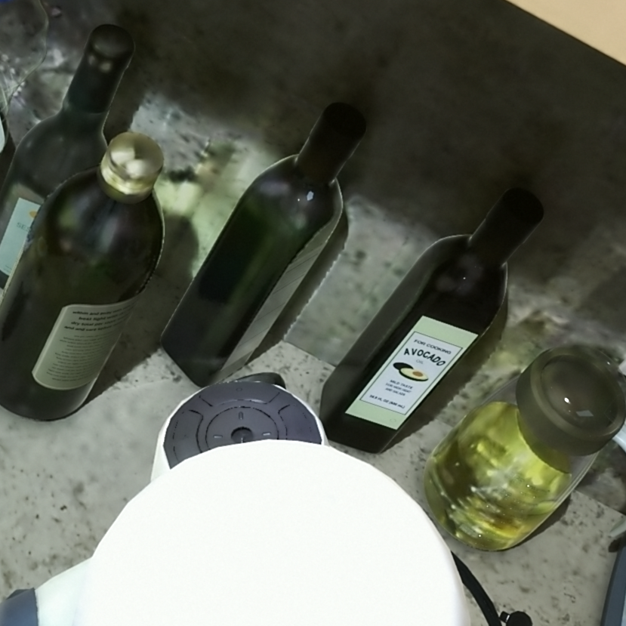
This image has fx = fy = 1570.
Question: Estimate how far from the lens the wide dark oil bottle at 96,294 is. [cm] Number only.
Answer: 96.1

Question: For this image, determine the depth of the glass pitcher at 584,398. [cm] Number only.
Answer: 104.9

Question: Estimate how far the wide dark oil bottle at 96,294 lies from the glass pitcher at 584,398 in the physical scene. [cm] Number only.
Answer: 33.3

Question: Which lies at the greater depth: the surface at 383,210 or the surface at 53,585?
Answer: surface at 383,210

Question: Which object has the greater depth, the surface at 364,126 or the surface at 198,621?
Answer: surface at 364,126

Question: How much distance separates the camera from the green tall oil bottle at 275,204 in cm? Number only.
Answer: 100.8

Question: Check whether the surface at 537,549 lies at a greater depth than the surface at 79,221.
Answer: Yes

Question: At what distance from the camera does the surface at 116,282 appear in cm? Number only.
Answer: 95.7

